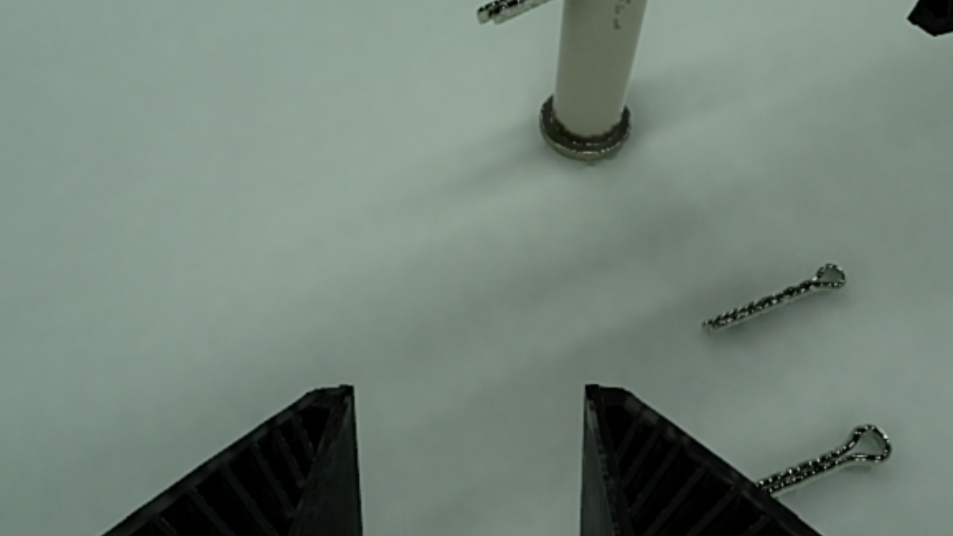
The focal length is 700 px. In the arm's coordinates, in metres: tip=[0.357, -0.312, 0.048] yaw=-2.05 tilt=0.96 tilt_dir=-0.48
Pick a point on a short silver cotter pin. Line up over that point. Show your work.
Short silver cotter pin: at (752, 307)
Going straight down, the gripper lands at: (481, 534)
Offset right in the image ≈ 0.066 m
Offset up in the image ≈ 0.049 m
Image right, in the arm's axes = (cos(yaw), sin(yaw)) = (cos(-2.05), sin(-2.05)) = (-0.461, -0.887)
Image up, in the arm's axes = (-sin(yaw), cos(yaw)) = (0.887, -0.461)
Move = offset right × image right + offset up × image up = 0.066 × (-0.461, -0.887) + 0.049 × (0.887, -0.461) = (0.013, -0.081) m
Goal = tip + move = (0.357, -0.312) + (0.013, -0.081) = (0.370, -0.393) m
Distance to move = √(0.013² + (-0.081)²) = 0.082 m
Lined up to begin with (within 0.02 m)? 0.082 ≥ 0.02, so no
